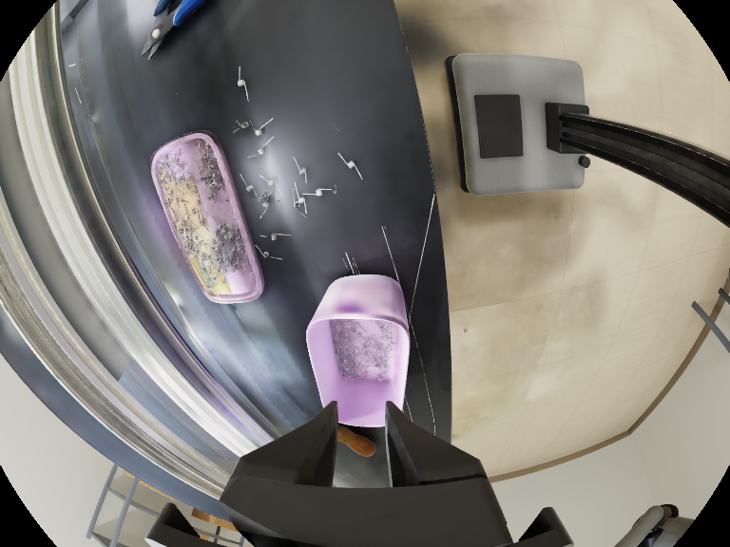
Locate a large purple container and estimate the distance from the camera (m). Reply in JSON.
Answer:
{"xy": [355, 379], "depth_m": 0.287}

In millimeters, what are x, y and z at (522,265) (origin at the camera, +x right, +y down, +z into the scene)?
(733, -38, 1185)

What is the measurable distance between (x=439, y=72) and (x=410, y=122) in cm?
90.3

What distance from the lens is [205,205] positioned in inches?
7.41

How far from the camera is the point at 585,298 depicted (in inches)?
49.94

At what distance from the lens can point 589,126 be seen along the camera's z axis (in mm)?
491

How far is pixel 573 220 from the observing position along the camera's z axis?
103.7 centimetres

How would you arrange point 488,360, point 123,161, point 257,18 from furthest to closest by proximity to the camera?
point 488,360 → point 123,161 → point 257,18

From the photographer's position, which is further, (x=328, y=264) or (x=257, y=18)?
(x=328, y=264)

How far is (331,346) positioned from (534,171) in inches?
34.79

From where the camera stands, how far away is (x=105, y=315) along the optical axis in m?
0.117

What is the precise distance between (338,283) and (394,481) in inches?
5.52

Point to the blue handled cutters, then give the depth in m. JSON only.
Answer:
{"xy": [171, 19], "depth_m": 0.103}

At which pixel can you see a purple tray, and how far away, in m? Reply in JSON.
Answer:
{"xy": [185, 161], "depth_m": 0.169}

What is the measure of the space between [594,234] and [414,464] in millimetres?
1505

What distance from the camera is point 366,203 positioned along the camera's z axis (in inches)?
7.32

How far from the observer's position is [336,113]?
15.4 centimetres

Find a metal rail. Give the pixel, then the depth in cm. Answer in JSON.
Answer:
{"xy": [82, 220], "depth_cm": 8.3}

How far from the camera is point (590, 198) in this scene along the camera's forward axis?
0.969 m

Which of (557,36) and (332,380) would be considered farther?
(557,36)

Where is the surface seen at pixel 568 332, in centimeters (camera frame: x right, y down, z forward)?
(125.9, 36.7, 141.4)
